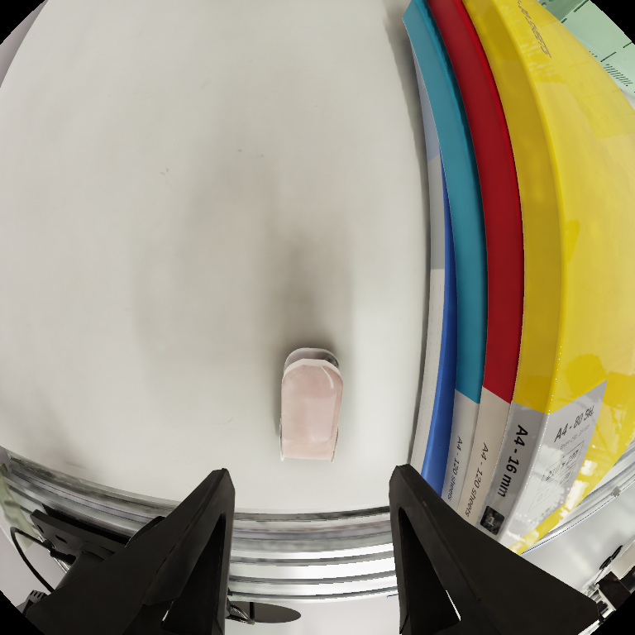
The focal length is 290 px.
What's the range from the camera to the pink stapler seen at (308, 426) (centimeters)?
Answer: 11.4 centimeters.
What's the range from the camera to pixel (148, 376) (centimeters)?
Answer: 14.1 centimeters.
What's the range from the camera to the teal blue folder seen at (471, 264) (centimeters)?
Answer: 10.6 centimeters.
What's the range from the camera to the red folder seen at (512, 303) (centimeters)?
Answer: 8.5 centimeters.
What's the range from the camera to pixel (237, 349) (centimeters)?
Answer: 14.0 centimeters.
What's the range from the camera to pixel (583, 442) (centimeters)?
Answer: 8.4 centimeters.
